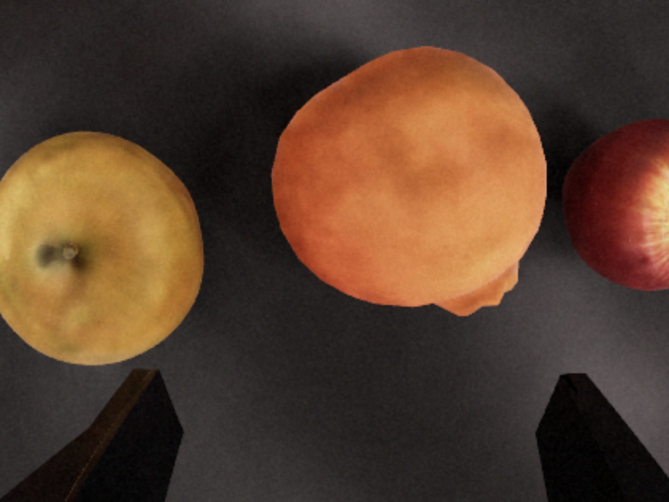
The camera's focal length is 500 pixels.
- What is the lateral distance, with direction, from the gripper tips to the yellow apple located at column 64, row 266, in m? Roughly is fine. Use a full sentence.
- Taken left-right from the claw, the yellow apple located at column 64, row 266 is located 0.10 m to the left.
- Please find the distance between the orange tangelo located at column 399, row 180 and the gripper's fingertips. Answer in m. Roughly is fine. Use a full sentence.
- The distance from the fingertips to the orange tangelo located at column 399, row 180 is 0.06 m.
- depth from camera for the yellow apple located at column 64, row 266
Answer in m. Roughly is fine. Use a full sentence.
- The camera is separated from the yellow apple located at column 64, row 266 by 0.14 m.
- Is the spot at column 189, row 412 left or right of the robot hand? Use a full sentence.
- With respect to the fingers, the spot at column 189, row 412 is located on the left.
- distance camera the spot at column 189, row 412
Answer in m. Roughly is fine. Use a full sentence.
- The camera sees the spot at column 189, row 412 at a depth of 0.22 m.
